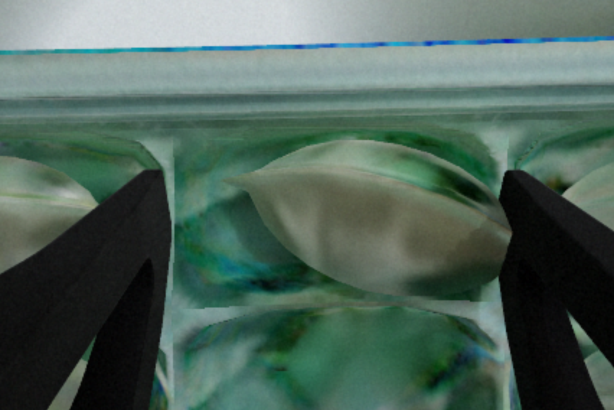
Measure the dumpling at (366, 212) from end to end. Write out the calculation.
Real size ≈ 4.7 cm
Edges: (237, 174), (505, 253)
Apparent size = √((505 - 237)² + (253 - 174)²) = 279 px
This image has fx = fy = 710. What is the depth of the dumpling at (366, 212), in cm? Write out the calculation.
Distance = focal length × real size / apparent size = 710 × 4.7 / 279 = 12.0 cm
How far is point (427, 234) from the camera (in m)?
0.116
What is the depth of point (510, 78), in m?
0.113
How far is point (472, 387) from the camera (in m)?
0.140
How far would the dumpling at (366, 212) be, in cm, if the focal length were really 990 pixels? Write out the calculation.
Distance = focal length × real size / apparent size = 990 × 4.7 / 279 = 16.7 cm
